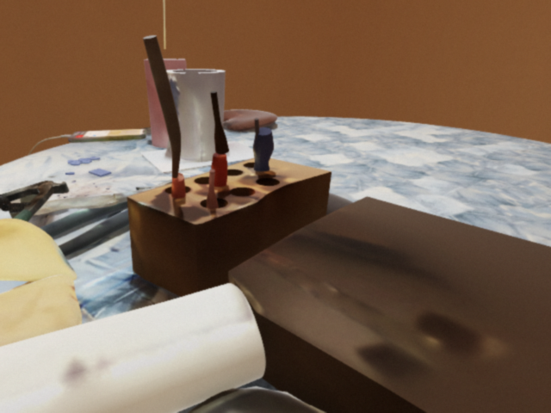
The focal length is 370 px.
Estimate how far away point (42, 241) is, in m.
0.296
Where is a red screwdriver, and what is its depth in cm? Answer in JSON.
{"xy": [219, 161], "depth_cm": 32.0}
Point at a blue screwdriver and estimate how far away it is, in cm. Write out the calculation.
Position in the image: (263, 146)
Endpoints: (263, 127), (263, 171)
Size in the image = 171 - 127 = 44 px
Real size ≈ 4.5 cm
Distance = focal length × real size / size in the image = 370 × 4.5 / 44 = 37.8 cm
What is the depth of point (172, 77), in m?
0.607
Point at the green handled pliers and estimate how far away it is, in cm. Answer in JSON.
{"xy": [37, 188], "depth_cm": 43.2}
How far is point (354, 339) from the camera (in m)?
0.191
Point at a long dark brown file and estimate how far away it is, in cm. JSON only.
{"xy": [162, 77], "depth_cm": 23.1}
